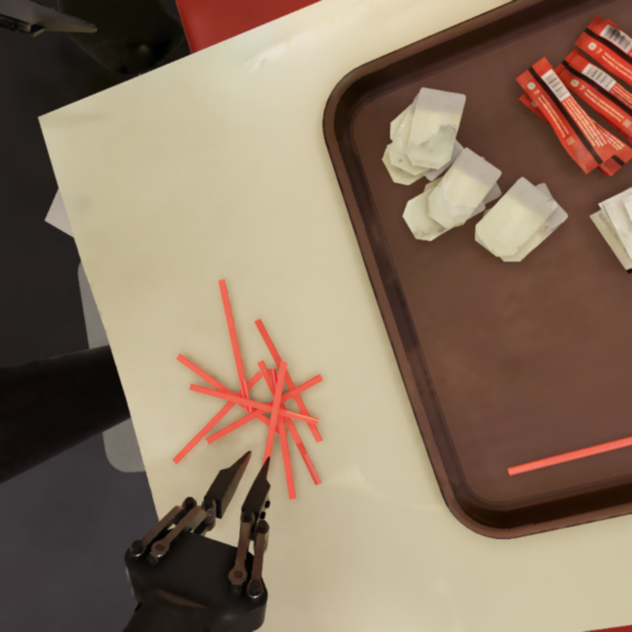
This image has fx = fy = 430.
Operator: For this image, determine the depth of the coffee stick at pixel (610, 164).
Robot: around 343 mm
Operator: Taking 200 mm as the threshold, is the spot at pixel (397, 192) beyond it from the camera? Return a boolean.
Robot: true
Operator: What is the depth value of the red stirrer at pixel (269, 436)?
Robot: around 406 mm
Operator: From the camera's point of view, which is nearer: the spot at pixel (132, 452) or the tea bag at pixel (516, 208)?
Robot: the tea bag at pixel (516, 208)
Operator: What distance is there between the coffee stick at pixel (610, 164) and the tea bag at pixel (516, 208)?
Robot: around 79 mm
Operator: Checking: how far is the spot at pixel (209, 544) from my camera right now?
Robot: around 281 mm
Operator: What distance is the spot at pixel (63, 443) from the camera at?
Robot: around 539 mm
